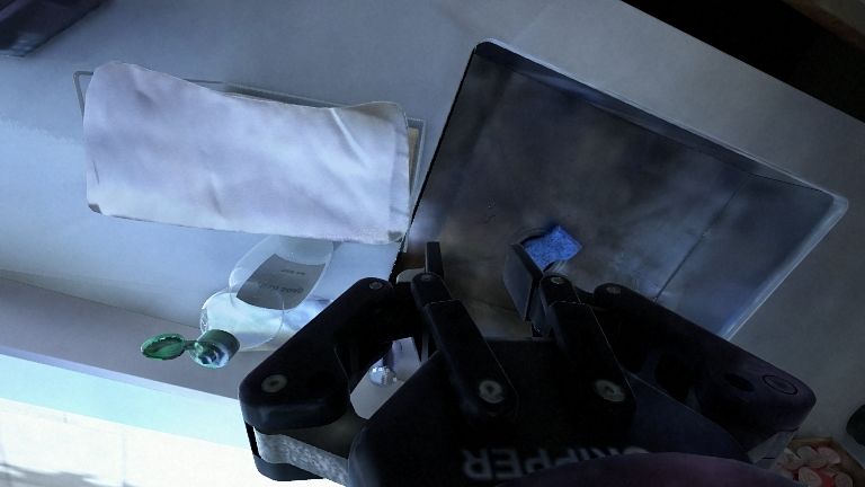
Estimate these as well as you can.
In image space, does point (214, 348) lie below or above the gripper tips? Point (214, 348) appears below the gripper tips in the image.
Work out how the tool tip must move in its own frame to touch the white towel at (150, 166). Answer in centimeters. Move the gripper 22.3 cm to the left, 3.3 cm up and 10.1 cm forward.
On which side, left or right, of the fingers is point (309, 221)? Pretty sure it's left.
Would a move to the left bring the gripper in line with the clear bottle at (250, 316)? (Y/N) Y
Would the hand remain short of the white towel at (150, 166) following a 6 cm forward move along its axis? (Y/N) Y
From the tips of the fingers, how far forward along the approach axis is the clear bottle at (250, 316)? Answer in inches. Still 3.5 in.
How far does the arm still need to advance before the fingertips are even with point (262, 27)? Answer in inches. About 10.8 in, forward only.
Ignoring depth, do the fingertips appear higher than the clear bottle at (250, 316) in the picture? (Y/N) Y.
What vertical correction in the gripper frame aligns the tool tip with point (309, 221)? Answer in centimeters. The gripper's vertical error to point (309, 221), expressed in its own frame, is 1.1 cm down.
